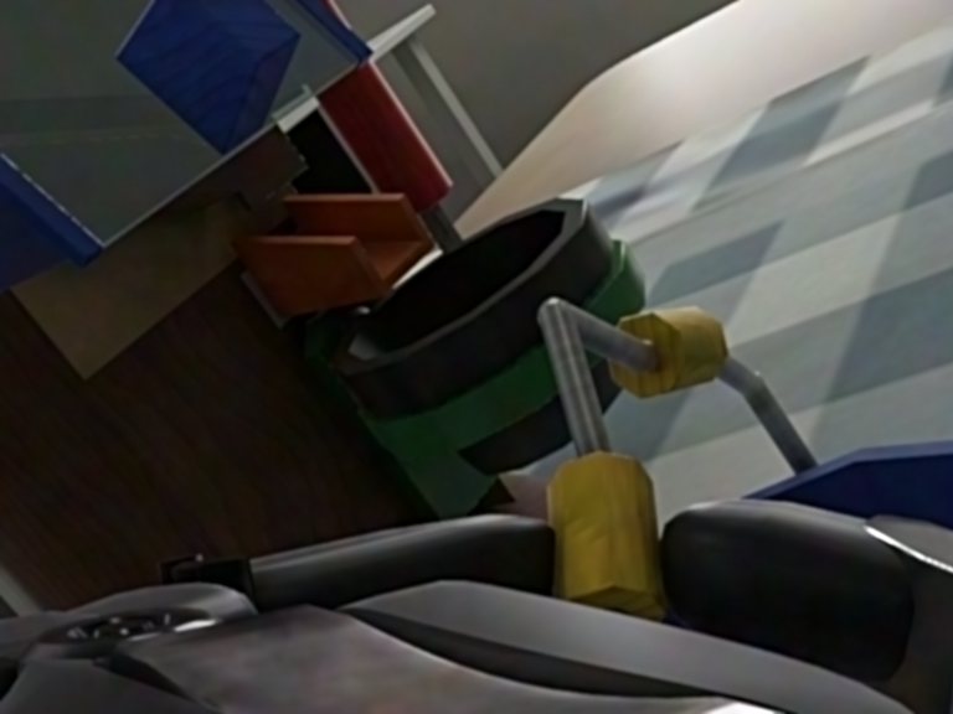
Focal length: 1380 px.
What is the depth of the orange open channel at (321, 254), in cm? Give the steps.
Real span ≈ 4.0 cm
Endpoints: (263, 293), (406, 199)
Span in pixels = √((406 - 263)² + (293 - 199)²) = 171 px
Distance from the camera = focal length · real span / span in pixels = 1380 · 4.0 / 171 = 32.3 cm
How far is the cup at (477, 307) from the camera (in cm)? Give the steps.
Real span ≈ 6.3 cm
Endpoints: (352, 398), (599, 219)
Span in pixels = √((599 - 352)² + (398 - 219)²) = 305 px
Distance from the camera = focal length · real span / span in pixels = 1380 · 6.3 / 305 = 28.5 cm
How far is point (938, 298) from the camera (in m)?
0.369
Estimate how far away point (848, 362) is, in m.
0.366
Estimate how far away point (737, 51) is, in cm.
80.6
